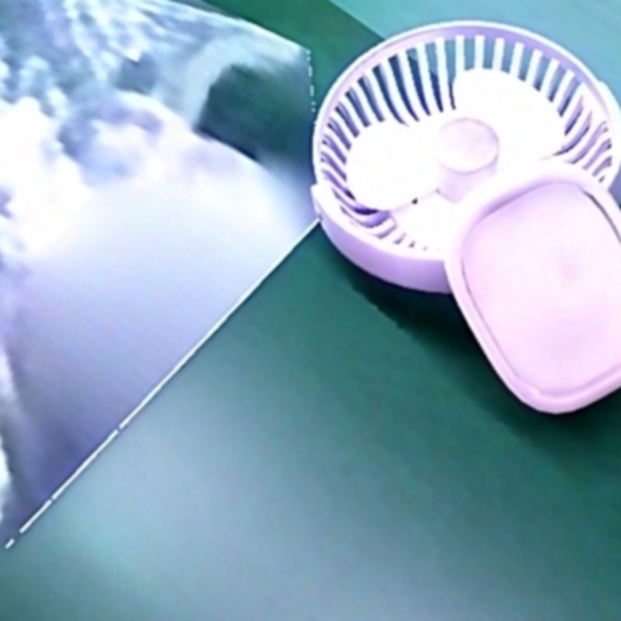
The estimated depth of the pale fan at (x=446, y=196) from the camera is 678 mm.
Looking through the camera, pixel (x=71, y=124) is about 726 mm away.
Relative to the camera, pixel (x=167, y=199) sits at a depth of 706 mm.
Judging by eye, pixel (x=581, y=21) is 762 mm from the camera.
